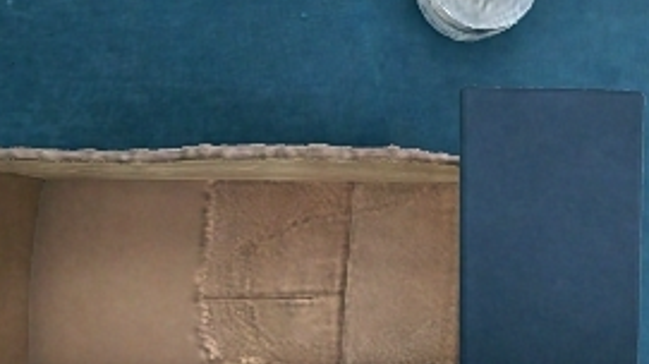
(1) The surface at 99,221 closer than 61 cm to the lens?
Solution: Yes
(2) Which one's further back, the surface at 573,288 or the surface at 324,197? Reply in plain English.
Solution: It would be the surface at 324,197.
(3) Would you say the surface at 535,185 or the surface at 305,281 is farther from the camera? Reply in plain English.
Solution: The surface at 305,281 is further.
